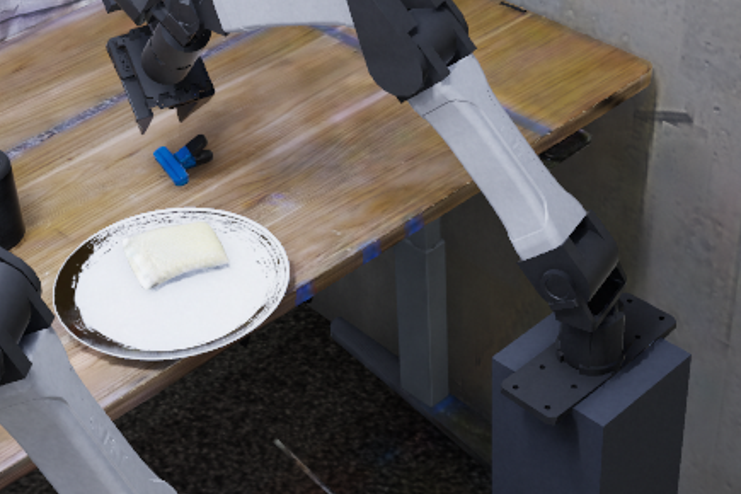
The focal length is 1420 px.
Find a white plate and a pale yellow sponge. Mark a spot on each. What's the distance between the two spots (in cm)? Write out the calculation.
White plate: at (184, 304), depth: about 155.1 cm
Pale yellow sponge: at (171, 256), depth: about 158.1 cm
Offset in the image plane: about 5.2 cm
Depth offset = 158.1 - 155.1 = 3.0 cm
Total distance = sqrt(offset in the image plane^2 + depth offset^2) = sqrt(5.2^2 + 3.0^2) = 6.0 cm
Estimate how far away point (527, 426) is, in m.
1.449
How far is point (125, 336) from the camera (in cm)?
151.4
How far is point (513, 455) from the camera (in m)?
1.490
